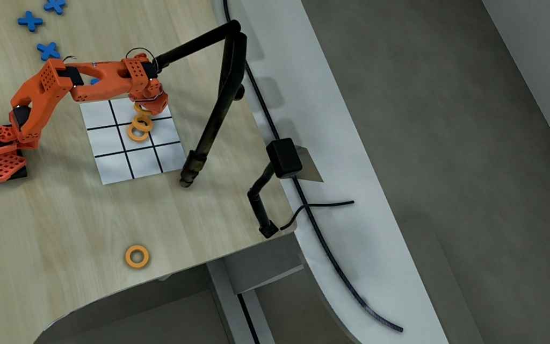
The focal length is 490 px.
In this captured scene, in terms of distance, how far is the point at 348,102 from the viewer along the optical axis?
2360 mm

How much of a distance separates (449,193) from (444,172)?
0.370 ft

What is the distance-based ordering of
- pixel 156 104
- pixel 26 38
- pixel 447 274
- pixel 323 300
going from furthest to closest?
pixel 447 274 > pixel 323 300 > pixel 26 38 > pixel 156 104

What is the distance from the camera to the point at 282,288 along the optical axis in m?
1.837

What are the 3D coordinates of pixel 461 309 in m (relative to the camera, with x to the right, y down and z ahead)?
(0.835, 0.616, 2.171)

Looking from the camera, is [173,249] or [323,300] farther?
[323,300]

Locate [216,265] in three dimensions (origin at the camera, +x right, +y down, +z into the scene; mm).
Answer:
(-211, 336, 1738)

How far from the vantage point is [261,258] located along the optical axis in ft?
4.909

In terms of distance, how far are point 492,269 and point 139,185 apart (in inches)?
77.11

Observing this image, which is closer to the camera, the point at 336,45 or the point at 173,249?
the point at 173,249

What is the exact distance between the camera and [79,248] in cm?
88.3

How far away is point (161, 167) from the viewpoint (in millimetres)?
1008

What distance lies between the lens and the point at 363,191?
4.128ft

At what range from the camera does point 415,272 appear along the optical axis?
4.040 ft

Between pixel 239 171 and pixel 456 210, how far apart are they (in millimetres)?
1641

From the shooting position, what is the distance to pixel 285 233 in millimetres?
1077

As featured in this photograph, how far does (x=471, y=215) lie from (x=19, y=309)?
7.050 ft
